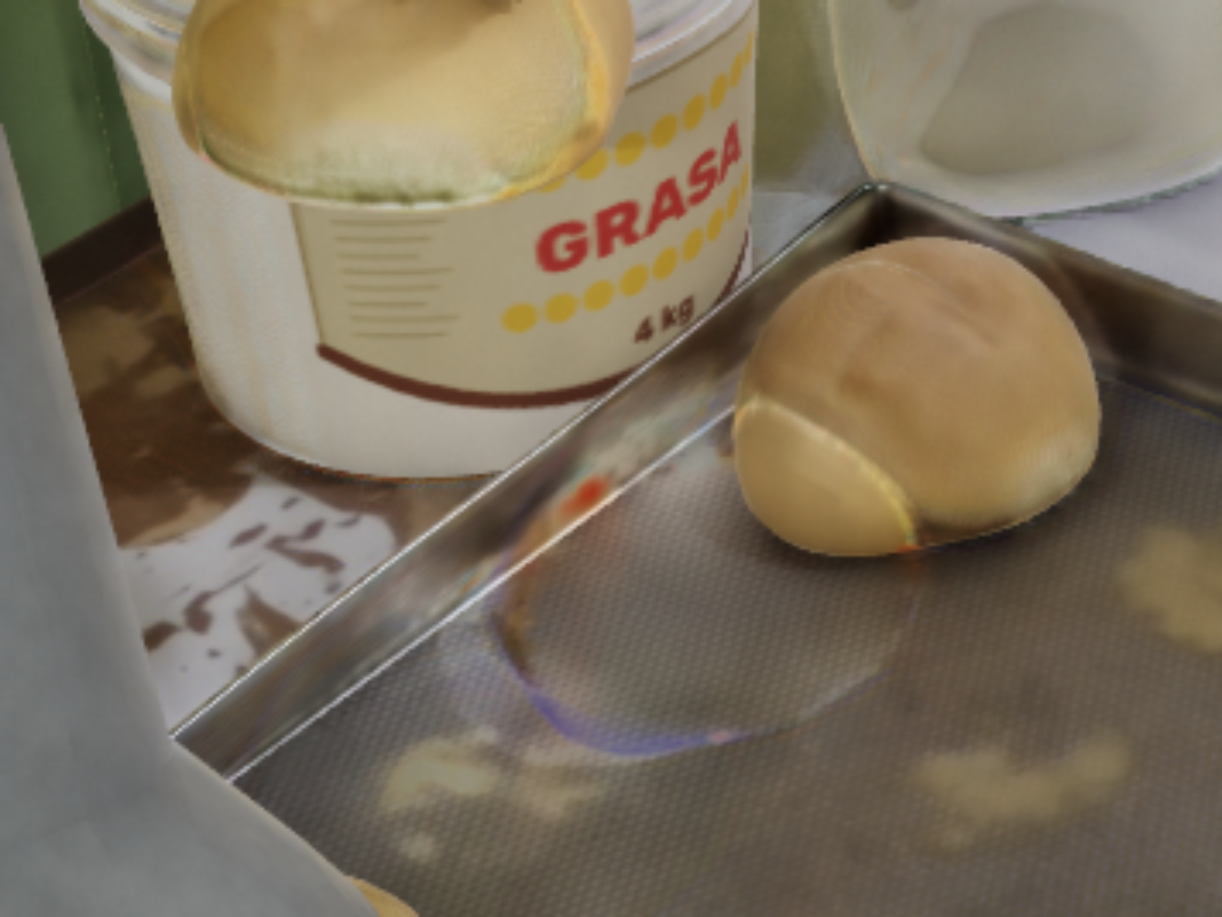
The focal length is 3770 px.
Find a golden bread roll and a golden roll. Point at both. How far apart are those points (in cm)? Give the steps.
Golden bread roll: at (382, 46), depth ≈ 92.0 cm
Golden roll: at (959, 393), depth ≈ 109.7 cm
Offset in the image plane ≈ 17.1 cm
Depth offset = 109.7 - 92.0 = 17.7 cm
Distance = √(offset in the image plane² + depth offset²) = √(17.1² + 17.7²) = 24.6 cm
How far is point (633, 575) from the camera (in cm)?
110.7
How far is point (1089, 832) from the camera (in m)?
1.00
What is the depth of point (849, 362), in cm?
109.5
